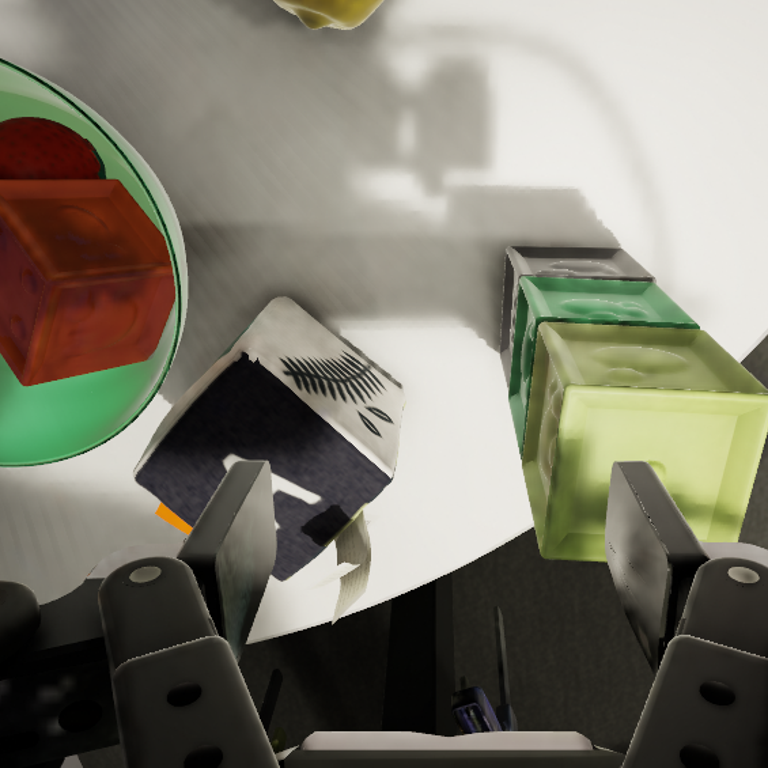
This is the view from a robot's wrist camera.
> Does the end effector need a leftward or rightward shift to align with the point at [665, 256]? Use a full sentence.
The point at [665, 256] is positioned to the gripper's right.
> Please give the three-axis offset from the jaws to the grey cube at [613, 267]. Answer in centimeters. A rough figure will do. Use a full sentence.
In the end effector's own frame, reaching the grey cube at [613, 267] takes a move of 7cm right, 2cm up and 18cm forward.
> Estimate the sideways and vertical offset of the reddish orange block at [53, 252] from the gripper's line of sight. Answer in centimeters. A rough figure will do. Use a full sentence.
In the wrist camera view, aligning the jaws with the reddish orange block at [53, 252] takes a move of 13cm left and 3cm up.
